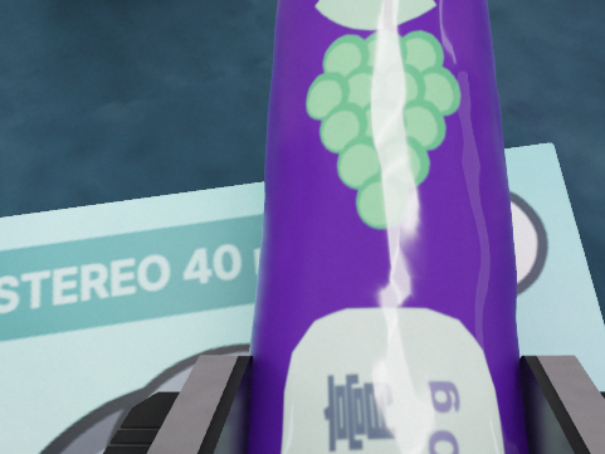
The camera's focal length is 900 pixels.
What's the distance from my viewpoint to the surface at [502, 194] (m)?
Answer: 0.123
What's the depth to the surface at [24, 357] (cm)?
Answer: 20.3
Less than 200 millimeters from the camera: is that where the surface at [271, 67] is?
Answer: no
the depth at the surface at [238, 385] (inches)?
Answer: 4.2
